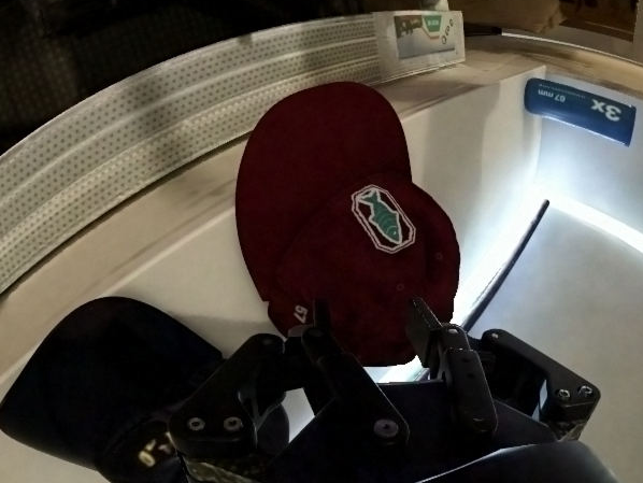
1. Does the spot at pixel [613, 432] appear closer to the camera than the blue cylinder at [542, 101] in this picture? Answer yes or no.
Yes.
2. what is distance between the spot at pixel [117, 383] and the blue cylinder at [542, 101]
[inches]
26.8 inches.
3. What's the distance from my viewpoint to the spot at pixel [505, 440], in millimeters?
62 millimeters.
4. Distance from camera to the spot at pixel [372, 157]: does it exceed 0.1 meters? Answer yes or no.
Yes.
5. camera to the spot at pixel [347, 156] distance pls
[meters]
0.227 meters.
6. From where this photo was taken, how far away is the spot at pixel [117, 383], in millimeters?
144 millimeters.
